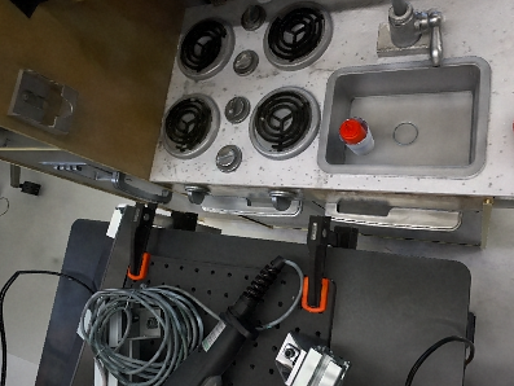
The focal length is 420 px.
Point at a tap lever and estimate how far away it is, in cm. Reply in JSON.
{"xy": [438, 22], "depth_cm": 60.1}
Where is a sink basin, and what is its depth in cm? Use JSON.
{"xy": [435, 126], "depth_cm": 68.4}
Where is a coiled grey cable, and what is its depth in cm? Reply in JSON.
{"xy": [102, 349], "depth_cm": 50.3}
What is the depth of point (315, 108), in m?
0.695
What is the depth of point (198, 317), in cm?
51.8
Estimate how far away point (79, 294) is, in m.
0.634
